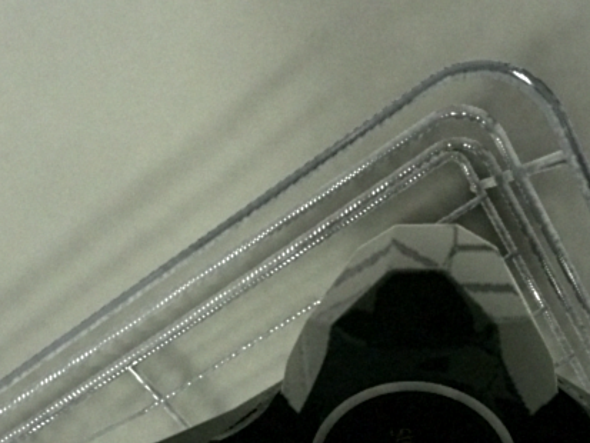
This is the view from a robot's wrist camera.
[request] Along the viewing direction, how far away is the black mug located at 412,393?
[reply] about 85 mm
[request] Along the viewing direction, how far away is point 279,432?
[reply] about 105 mm
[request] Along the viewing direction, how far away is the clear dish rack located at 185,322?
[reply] about 203 mm
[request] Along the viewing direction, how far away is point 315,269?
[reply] about 242 mm
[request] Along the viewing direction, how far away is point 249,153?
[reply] about 244 mm
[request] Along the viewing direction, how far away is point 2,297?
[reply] about 296 mm
